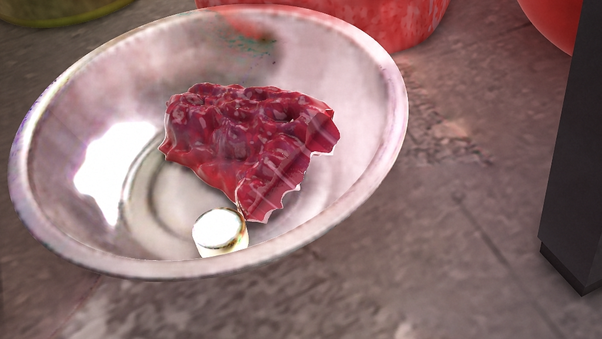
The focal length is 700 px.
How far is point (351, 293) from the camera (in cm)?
56.9
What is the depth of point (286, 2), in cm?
71.8
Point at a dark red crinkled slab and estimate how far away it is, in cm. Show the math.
Position in the image: (203, 129)
Edge pixels: (207, 184), (279, 88)
Span in the image = √((279 - 207)² + (184 - 88)²) = 120 px
Actual span ≈ 11.3 cm
Distance = focal length × actual span / span in the image = 700 × 11.3 / 120 = 65.9 cm
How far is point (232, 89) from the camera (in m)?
0.663
